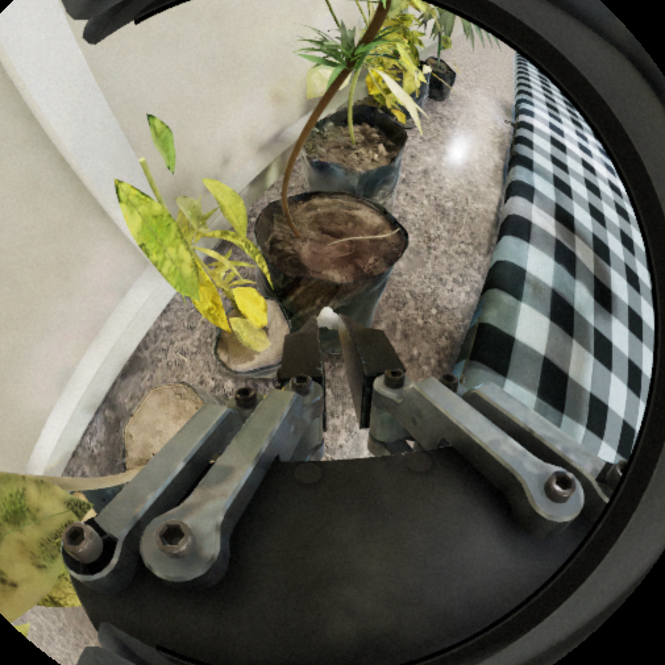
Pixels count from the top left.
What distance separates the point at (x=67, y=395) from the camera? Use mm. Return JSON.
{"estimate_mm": 255}
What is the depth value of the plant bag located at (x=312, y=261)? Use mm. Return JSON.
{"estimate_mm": 253}
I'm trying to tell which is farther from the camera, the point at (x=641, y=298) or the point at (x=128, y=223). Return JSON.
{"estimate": "point at (x=641, y=298)"}
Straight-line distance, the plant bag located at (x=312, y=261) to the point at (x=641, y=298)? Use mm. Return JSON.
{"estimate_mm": 598}
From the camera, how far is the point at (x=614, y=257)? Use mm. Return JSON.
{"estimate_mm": 356}
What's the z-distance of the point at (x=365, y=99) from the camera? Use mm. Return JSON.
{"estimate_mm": 367}
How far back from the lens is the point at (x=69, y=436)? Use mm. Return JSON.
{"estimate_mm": 254}
